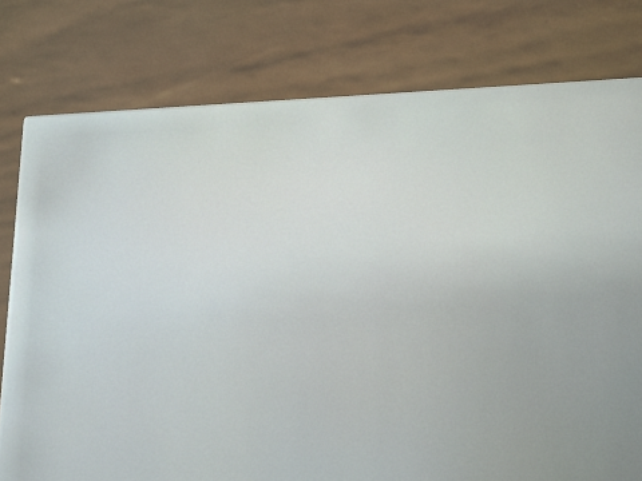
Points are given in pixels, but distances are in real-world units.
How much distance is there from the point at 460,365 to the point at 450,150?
21mm

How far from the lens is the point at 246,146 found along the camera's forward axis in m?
0.099

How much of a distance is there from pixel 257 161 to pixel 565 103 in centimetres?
3.0

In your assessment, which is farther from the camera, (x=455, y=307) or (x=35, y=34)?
(x=35, y=34)

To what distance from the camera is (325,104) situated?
0.330 ft

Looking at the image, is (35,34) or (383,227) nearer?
(383,227)

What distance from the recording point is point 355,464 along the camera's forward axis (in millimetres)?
85

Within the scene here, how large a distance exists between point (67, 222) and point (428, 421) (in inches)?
1.49

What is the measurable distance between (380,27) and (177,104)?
0.039m

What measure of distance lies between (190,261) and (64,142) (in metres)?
0.018

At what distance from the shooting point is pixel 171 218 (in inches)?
3.76

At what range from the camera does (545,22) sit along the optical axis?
185 millimetres

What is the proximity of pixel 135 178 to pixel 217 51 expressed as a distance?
9.1 centimetres

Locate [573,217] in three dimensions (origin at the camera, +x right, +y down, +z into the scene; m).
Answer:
(0.023, -0.002, 0.094)

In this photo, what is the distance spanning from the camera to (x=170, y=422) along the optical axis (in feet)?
0.286

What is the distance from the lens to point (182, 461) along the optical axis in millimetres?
86

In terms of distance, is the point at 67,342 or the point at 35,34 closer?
the point at 67,342

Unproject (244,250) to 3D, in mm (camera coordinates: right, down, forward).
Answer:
(-7, 1, 94)

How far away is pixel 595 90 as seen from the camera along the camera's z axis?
10.0 centimetres

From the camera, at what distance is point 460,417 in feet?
0.284

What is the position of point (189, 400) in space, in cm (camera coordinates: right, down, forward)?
(-1.1, 1.4, 8.8)
